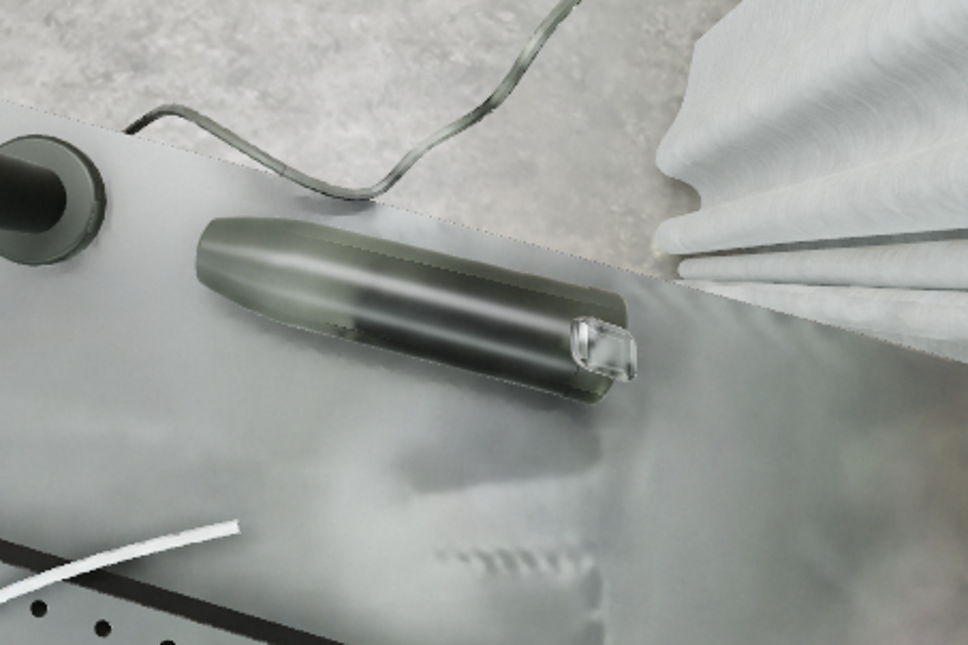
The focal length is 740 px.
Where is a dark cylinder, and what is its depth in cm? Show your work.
Pixel: (315, 289)
Opposite edges: (196, 253), (636, 355)
Apparent size = √((636 − 196)² + (355 − 253)²) = 452 px
True size ≈ 14.9 cm
Distance from the camera = focal length × true size ÷ apparent size = 740 × 14.9 ÷ 452 = 24.4 cm
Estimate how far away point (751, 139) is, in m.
0.913
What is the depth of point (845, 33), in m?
0.690
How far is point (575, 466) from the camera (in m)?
0.279
